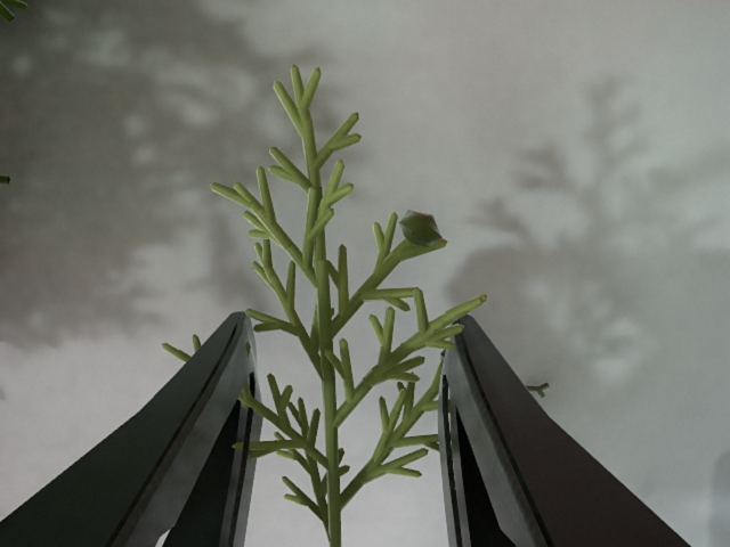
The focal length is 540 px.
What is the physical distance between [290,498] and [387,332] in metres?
0.049

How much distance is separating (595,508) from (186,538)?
0.068 m

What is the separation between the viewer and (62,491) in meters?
0.062

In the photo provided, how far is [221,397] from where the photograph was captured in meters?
0.086

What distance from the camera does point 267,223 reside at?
3.73 inches

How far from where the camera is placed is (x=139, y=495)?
0.204 feet

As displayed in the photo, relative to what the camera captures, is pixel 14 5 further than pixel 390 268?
Yes

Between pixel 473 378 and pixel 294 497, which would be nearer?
pixel 473 378

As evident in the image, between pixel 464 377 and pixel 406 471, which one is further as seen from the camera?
pixel 406 471

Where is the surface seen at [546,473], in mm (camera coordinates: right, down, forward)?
(22, 24, 65)

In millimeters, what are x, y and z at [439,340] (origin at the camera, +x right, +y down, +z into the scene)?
(13, 12, 97)

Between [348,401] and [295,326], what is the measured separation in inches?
0.69

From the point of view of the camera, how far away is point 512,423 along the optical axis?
7.5cm

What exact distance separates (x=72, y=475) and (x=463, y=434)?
65mm

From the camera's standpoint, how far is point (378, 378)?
0.327 ft

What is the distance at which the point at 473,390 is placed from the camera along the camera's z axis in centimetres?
8.3

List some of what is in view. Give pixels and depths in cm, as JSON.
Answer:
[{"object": "green sprig", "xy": [427, 228], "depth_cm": 9.3}]

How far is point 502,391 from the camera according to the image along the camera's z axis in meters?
0.082
